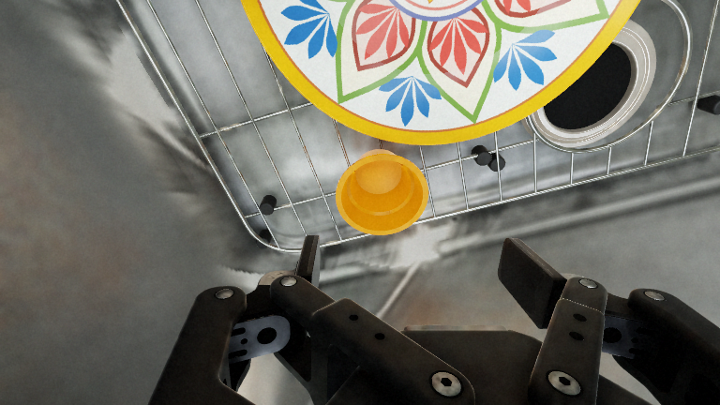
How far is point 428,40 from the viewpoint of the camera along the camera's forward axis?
253 millimetres

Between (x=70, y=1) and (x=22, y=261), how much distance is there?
7.02 inches

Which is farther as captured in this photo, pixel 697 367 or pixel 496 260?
pixel 496 260

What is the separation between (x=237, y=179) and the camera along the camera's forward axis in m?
0.344

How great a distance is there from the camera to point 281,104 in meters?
0.309

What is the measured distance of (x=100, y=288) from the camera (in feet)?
0.680

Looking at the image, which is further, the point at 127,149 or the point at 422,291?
the point at 422,291

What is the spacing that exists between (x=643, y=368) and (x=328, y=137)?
10.82 inches

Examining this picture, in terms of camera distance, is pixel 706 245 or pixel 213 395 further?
pixel 706 245

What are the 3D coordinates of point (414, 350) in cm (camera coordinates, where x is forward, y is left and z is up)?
(7.7, -1.2, -3.3)

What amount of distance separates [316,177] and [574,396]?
10.64 inches

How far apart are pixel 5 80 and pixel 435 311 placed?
0.319m

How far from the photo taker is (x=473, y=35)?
0.826ft

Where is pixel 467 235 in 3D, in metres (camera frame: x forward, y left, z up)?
(0.346, -0.109, -0.034)

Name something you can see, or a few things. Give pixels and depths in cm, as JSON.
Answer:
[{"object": "sink grid rack", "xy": [712, 107], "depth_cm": 29.2}]

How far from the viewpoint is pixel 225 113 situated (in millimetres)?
310

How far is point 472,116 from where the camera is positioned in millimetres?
270

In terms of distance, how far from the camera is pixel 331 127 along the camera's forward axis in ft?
1.058
